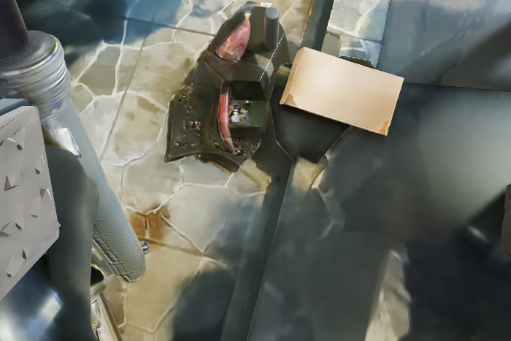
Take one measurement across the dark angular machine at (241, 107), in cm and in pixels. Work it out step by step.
Real size: about 27.5 cm
Endpoints: (168, 155), (288, 77)
Size in the image = sqrt((288 - 168)^2 + (155 - 77)^2) = 143 px
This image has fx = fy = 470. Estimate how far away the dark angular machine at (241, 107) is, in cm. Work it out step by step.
Depth = focal length * real size / size in the image = 470 * 27.5 / 143 = 90.4 cm
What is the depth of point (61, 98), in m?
0.36
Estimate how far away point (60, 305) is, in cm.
31.0
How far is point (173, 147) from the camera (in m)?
0.90
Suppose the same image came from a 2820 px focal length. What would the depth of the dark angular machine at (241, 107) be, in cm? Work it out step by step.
Depth = focal length * real size / size in the image = 2820 * 27.5 / 143 = 542.3 cm
